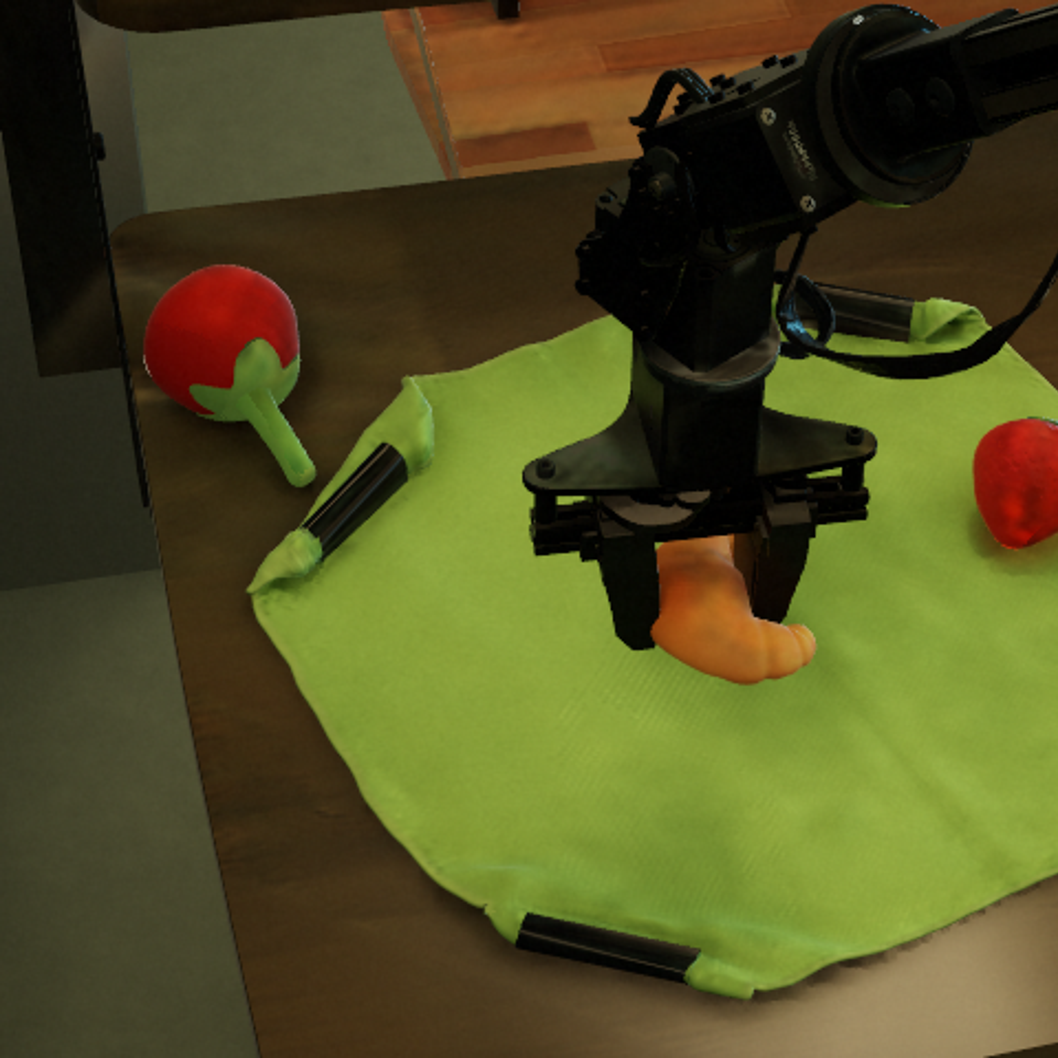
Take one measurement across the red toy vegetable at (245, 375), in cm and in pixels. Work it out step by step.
Actual span ~ 4.6 cm
Opposite edges: (214, 420), (293, 309)
Span in pixels = sqrt((293 - 214)**2 + (420 - 309)**2) = 136 px
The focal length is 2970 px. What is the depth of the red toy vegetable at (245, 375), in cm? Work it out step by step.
Depth = focal length * actual span / span in pixels = 2970 * 4.6 / 136 = 100.5 cm
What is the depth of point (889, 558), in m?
0.997
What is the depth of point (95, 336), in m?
1.085
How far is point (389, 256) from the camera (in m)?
1.098
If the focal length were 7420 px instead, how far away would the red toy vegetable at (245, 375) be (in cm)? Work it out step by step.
Depth = focal length * actual span / span in pixels = 7420 * 4.6 / 136 = 251.0 cm
